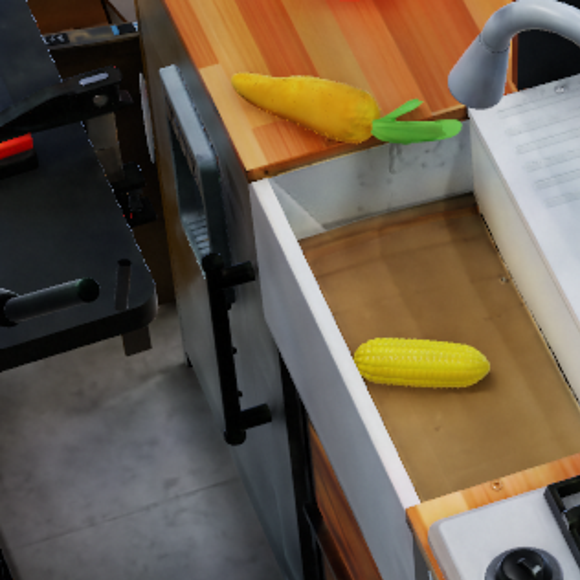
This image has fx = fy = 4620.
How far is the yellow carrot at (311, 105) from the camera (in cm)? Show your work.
True size ≈ 16.3 cm
Edge pixels: (233, 87), (451, 137)
Size in pixels = √((451 - 233)² + (137 - 87)²) = 224 px
Distance from the camera = focal length · true size / size in pixels = 4620 · 16.3 / 224 = 336.2 cm
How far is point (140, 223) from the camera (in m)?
3.07
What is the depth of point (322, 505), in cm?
339.9
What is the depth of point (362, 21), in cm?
326.0
